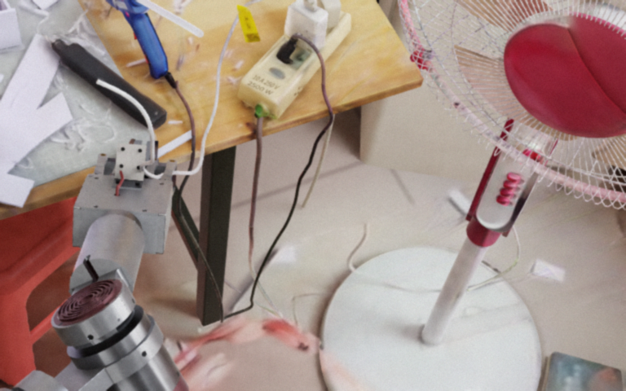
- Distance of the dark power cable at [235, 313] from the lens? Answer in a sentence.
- The dark power cable at [235, 313] lies at roughly 155.0 centimetres from the camera.
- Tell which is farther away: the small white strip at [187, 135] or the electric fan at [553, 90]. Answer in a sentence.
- From the camera's viewpoint, the farther of the small white strip at [187, 135] and the electric fan at [553, 90] is the small white strip.
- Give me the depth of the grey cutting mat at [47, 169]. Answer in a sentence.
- Looking through the camera, the grey cutting mat at [47, 169] is about 112.6 centimetres away.
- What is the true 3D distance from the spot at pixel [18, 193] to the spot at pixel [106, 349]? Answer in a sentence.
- The spot at pixel [18, 193] and the spot at pixel [106, 349] are 37.4 centimetres apart.
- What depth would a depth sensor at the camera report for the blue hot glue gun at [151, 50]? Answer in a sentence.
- The distance from the camera to the blue hot glue gun at [151, 50] is 118.2 centimetres.
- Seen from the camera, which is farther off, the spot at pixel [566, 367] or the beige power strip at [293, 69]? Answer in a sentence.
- Of the spot at pixel [566, 367] and the beige power strip at [293, 69], the one sitting further away is the spot at pixel [566, 367].
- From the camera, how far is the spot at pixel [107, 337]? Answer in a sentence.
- The camera is separated from the spot at pixel [107, 337] by 78.1 centimetres.
